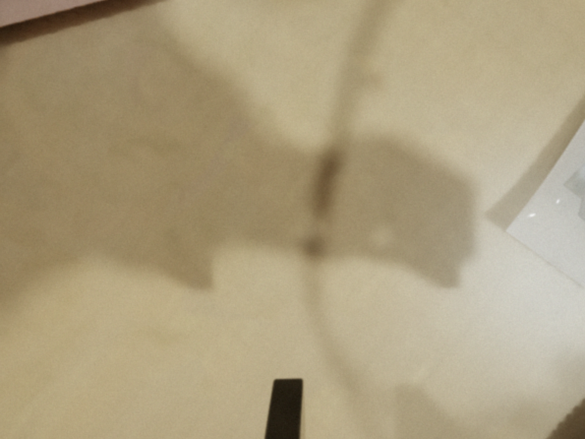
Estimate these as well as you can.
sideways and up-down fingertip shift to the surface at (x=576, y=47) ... right: 53 mm; up: 96 mm
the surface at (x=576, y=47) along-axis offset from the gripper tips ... 64 mm
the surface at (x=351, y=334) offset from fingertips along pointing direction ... 62 mm
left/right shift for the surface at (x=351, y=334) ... left: 24 mm
